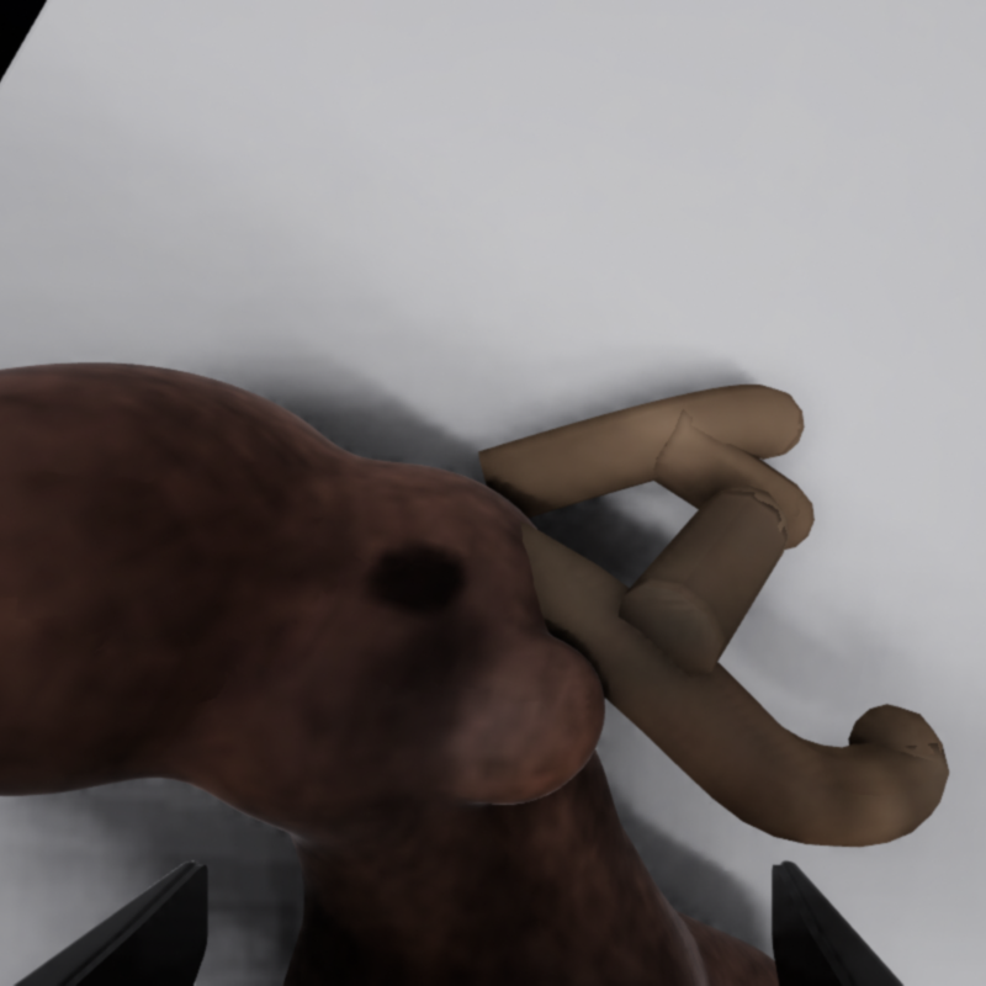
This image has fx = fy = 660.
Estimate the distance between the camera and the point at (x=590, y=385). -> 12 centimetres
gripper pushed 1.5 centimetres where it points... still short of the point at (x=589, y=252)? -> yes
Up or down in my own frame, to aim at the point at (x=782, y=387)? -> up
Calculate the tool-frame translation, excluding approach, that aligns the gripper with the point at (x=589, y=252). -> 1 centimetre to the right, then 10 centimetres up
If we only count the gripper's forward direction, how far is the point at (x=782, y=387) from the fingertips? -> 4 centimetres
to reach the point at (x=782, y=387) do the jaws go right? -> yes
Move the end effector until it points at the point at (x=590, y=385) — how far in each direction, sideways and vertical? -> 1 centimetre to the right, then 7 centimetres up
